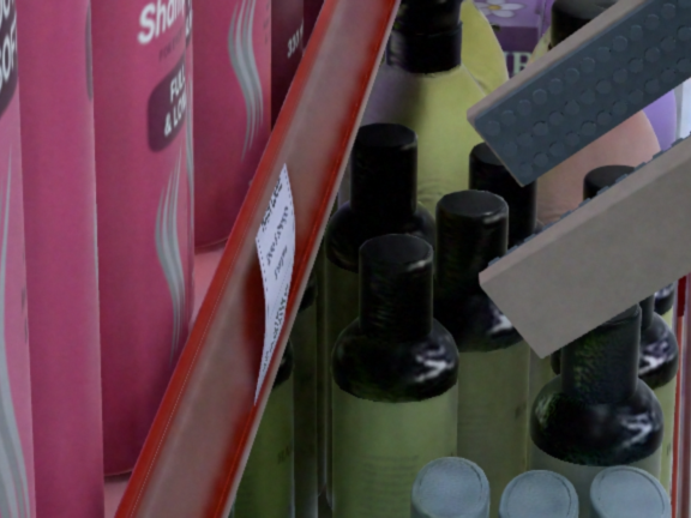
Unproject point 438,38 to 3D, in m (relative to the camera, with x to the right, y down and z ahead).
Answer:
(0.037, -0.087, 1.046)

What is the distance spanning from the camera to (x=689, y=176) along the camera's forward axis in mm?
480

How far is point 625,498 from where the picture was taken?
865 millimetres

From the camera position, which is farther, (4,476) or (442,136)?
(442,136)

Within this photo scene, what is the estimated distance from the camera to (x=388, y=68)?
1061 mm

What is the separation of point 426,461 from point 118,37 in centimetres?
49.6

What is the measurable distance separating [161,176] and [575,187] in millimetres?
560

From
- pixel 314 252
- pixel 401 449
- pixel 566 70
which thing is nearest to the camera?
pixel 566 70

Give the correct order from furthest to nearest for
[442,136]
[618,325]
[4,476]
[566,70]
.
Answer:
1. [442,136]
2. [618,325]
3. [566,70]
4. [4,476]

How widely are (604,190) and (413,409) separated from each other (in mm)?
440

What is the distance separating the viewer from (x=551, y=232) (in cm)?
49.2

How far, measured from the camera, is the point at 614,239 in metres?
0.49

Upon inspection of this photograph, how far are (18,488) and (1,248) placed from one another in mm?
40

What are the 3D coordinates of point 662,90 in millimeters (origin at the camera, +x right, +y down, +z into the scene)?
(67, -35, 554)

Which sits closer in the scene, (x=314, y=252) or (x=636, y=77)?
(x=636, y=77)

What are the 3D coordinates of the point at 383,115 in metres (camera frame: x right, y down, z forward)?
(0.015, -0.057, 1.056)

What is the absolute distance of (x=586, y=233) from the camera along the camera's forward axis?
0.49 metres

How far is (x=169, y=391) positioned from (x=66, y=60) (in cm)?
8.9

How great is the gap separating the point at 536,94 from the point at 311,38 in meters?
0.09

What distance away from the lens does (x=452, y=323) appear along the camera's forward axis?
0.95 m

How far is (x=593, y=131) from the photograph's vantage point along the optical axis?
0.56m

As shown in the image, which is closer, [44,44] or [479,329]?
[44,44]

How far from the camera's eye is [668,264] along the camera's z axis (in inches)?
19.28
